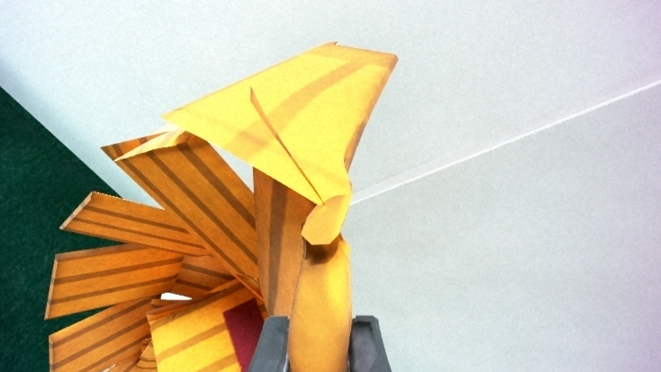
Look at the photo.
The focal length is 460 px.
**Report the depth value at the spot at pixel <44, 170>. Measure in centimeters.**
Around 49.1 cm

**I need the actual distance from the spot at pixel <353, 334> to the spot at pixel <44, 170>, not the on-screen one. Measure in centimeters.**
Around 50.1 cm

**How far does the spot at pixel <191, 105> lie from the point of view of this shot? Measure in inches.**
Around 5.2 in

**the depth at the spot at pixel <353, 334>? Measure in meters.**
Around 0.098 m

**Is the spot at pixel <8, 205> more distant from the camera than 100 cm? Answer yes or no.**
No

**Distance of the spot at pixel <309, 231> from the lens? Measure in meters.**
Around 0.094 m

